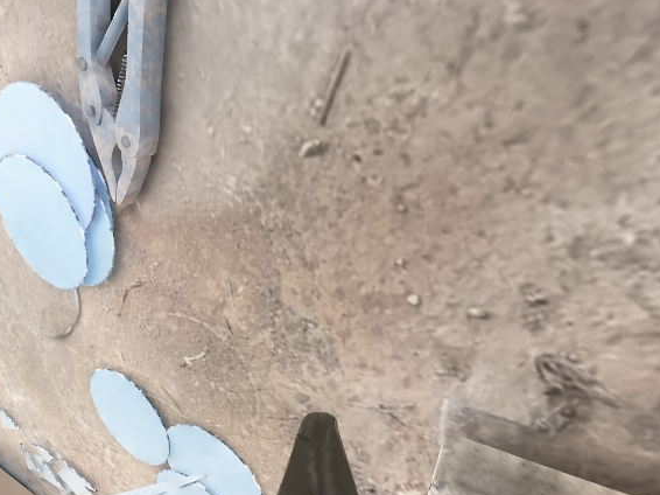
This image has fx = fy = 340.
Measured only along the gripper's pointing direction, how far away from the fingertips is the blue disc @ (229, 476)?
about 129 mm
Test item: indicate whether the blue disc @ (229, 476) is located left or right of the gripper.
left
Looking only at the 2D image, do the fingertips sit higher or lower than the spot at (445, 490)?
higher
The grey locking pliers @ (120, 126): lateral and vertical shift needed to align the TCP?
left 120 mm; up 58 mm
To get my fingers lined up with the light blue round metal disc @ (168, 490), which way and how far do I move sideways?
left 81 mm
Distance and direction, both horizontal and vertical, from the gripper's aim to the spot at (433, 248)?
right 54 mm; up 11 mm
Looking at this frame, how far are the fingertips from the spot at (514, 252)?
about 112 mm
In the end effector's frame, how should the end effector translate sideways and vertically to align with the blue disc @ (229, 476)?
left 84 mm; down 238 mm
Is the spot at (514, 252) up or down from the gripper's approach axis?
up
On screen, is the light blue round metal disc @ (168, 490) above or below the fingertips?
below
